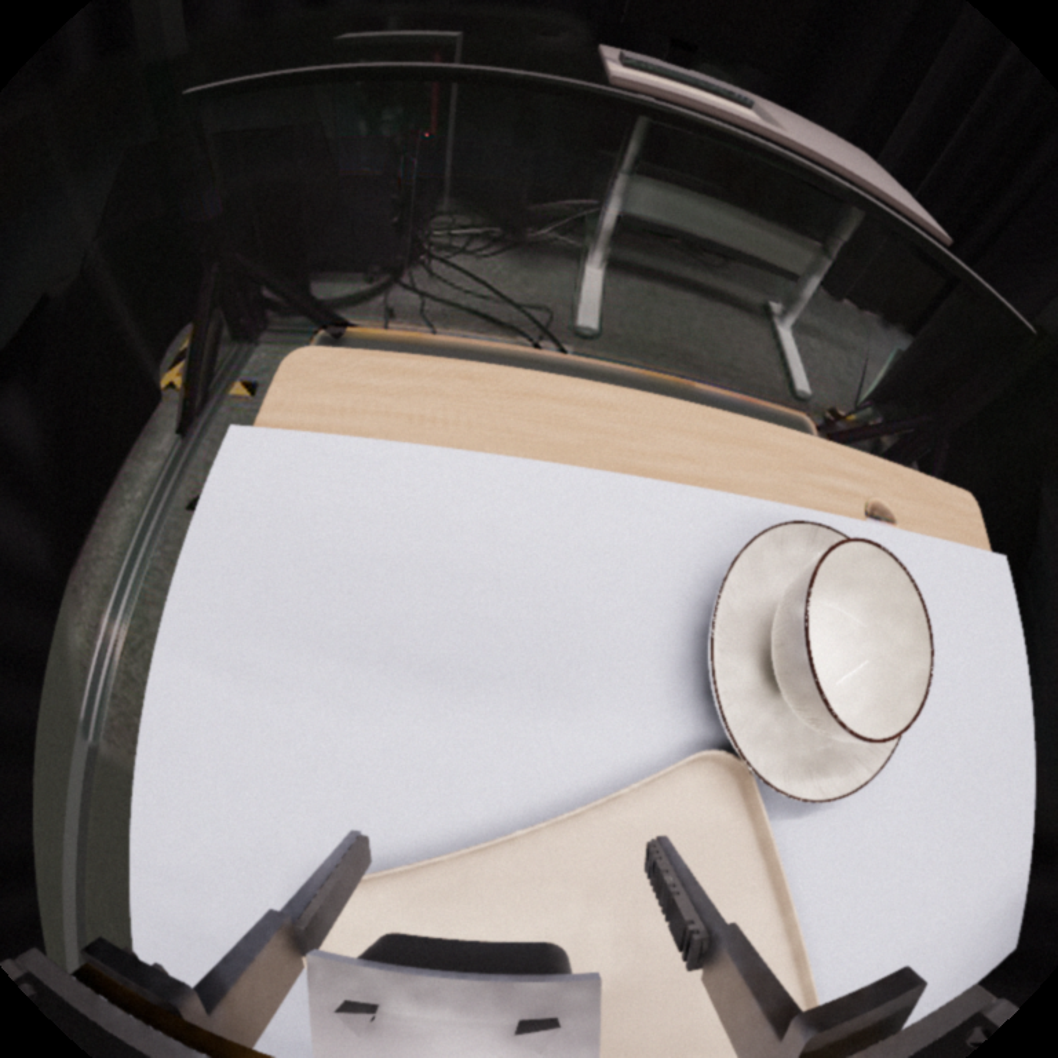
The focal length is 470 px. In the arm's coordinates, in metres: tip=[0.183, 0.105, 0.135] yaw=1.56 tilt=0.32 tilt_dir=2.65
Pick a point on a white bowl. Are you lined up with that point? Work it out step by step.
White bowl: pixel (871, 693)
Going straight down, the gripper lands at: (487, 811)
Gap right in the picture ≈ 0.238 m
Gap up in the picture ≈ 0.046 m
Picture right, in the arm's axes = (cos(yaw), sin(yaw)) = (cos(1.56), sin(1.56)) = (0.011, 1.000)
Picture up, in the arm's axes = (-sin(yaw), cos(yaw)) = (-1.000, 0.011)
Move = gap right × picture right + gap up × picture up = 0.238 × (0.011, 1.000) + 0.046 × (-1.000, 0.011) = (-0.043, 0.239) m
Goal = tip + move = (0.183, 0.105) + (-0.043, 0.239) = (0.140, 0.344) m
Length of the move = √((-0.043)² + 0.239²) = 0.243 m
Lined up (within 0.02 m)? 0.243 ≥ 0.02, so no
